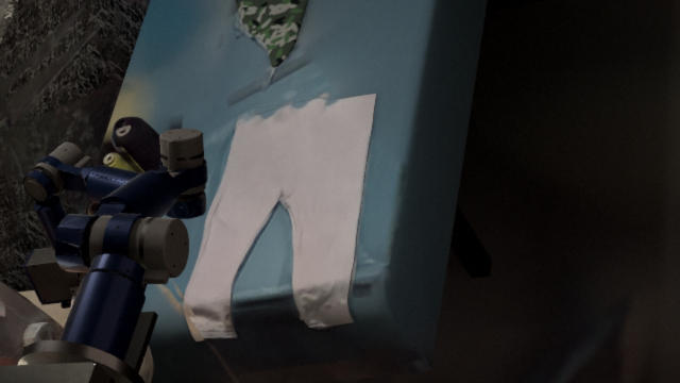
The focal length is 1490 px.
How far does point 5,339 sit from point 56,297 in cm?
12.5

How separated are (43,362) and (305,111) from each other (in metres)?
1.209

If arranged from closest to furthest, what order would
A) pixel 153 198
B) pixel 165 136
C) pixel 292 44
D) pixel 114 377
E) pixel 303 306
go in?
1. pixel 114 377
2. pixel 153 198
3. pixel 165 136
4. pixel 303 306
5. pixel 292 44

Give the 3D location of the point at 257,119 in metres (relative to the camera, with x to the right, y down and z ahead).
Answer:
(-0.161, -0.140, 2.902)

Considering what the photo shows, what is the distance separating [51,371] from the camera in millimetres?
1669

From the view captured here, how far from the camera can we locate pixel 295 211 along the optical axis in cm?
270.2

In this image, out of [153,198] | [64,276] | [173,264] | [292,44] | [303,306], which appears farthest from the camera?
[292,44]

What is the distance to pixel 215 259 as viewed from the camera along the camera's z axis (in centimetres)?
271.5

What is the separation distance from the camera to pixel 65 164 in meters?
2.332

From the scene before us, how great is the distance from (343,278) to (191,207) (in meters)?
0.461

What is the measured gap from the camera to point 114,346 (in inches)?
69.50

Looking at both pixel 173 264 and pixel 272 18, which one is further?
pixel 272 18

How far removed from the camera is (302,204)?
2.704 metres

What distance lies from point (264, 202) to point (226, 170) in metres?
0.140

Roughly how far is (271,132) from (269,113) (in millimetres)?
54

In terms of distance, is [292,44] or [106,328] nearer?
[106,328]

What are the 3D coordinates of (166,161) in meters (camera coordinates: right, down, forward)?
(-0.252, -0.044, 2.152)

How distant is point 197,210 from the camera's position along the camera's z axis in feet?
7.130

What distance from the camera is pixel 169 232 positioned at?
183.2 centimetres

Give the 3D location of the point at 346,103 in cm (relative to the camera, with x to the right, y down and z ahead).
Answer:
(1.3, -16.6, 281.9)

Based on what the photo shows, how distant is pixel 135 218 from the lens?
1853 mm

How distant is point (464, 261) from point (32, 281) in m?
1.086

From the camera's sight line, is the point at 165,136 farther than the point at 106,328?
Yes
